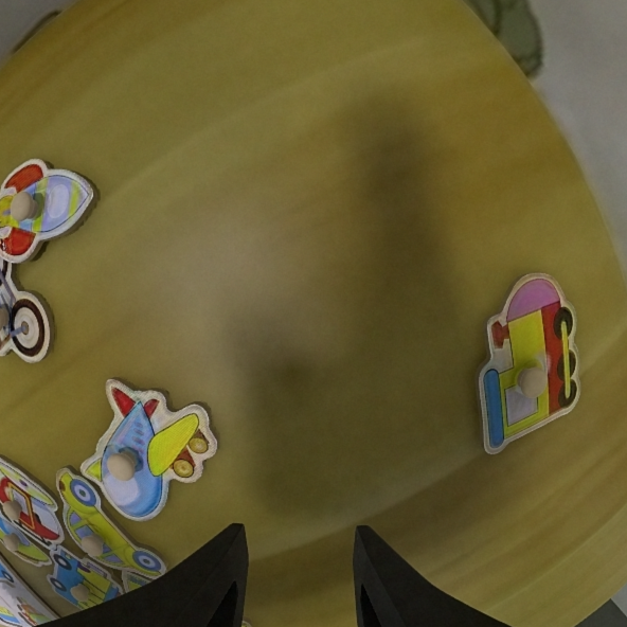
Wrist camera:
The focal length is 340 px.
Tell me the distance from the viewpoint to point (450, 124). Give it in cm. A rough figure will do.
About 11 centimeters.
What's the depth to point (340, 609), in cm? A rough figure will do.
About 13 centimeters.
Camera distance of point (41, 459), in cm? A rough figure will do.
About 12 centimeters.
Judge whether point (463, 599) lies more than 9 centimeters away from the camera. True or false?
True.
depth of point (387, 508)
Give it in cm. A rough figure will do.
About 12 centimeters.
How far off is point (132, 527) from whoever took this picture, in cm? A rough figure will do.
About 12 centimeters.
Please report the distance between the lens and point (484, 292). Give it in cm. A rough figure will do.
About 11 centimeters.
